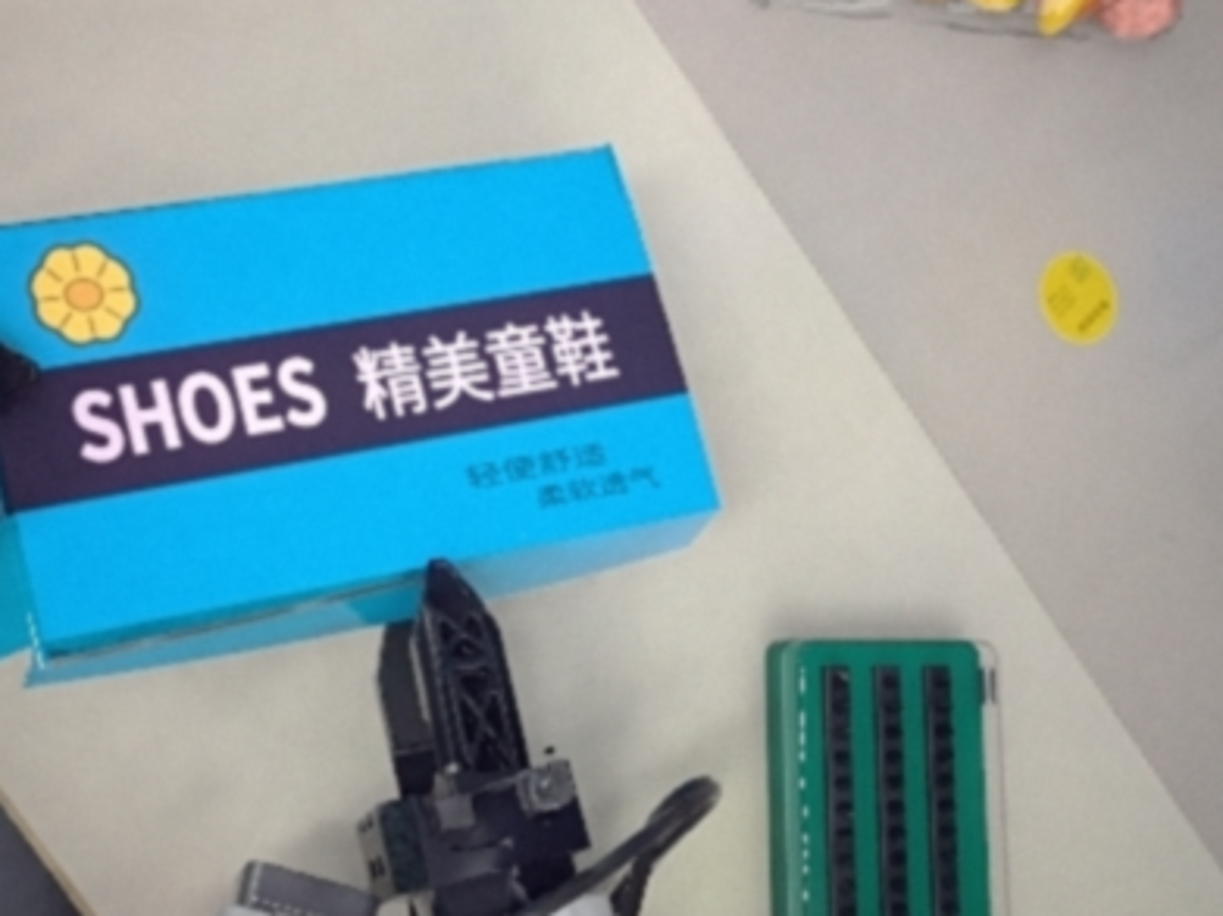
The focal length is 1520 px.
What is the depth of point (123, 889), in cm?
55.4
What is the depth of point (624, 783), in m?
0.621
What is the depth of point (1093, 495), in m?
0.717
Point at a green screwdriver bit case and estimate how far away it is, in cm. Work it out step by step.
Location: (858, 823)
Opposite edges: (769, 830), (1006, 825)
Span in pixels = √((1006 - 769)² + (830 - 825)²) = 237 px
Actual span ≈ 10.2 cm
Distance = focal length × actual span / span in pixels = 1520 × 10.2 / 237 = 65.4 cm
